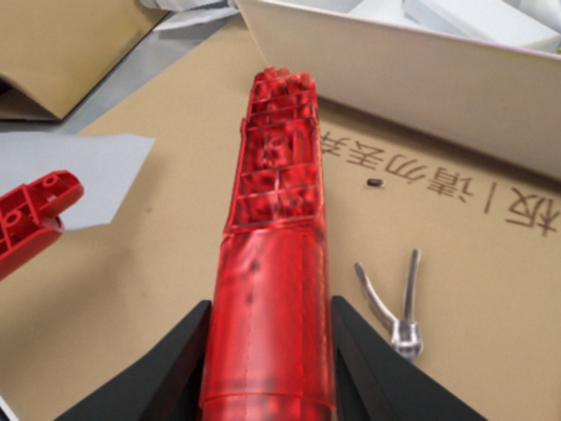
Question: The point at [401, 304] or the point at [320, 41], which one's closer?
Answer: point at [401, 304]

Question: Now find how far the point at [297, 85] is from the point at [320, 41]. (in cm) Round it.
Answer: 9

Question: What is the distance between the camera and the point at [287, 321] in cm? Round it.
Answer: 9

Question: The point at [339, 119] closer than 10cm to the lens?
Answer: No.

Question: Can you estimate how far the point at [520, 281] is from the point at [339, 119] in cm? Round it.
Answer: 16

